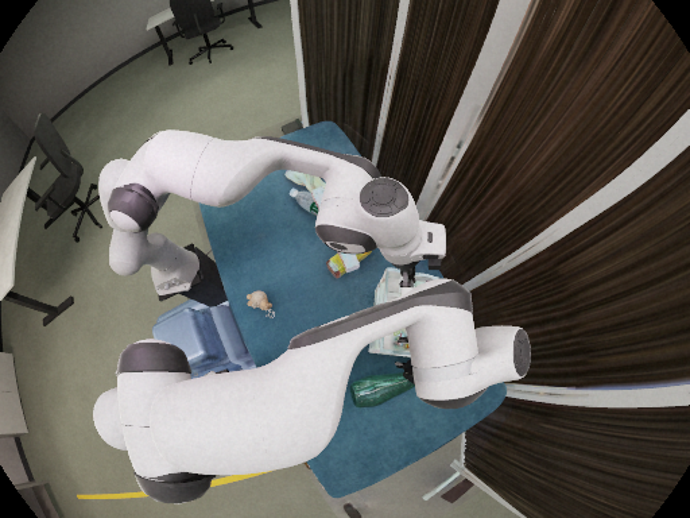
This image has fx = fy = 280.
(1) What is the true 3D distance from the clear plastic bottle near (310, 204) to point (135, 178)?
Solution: 66.2 centimetres
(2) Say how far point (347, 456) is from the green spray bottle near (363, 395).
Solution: 25.3 centimetres
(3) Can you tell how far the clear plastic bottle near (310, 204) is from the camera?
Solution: 97.6 centimetres
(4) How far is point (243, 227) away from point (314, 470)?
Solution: 91.0 centimetres
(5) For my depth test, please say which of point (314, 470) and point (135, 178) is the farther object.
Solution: point (314, 470)
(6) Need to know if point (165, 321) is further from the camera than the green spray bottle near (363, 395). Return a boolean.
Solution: true
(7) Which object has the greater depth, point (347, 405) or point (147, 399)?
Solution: point (347, 405)
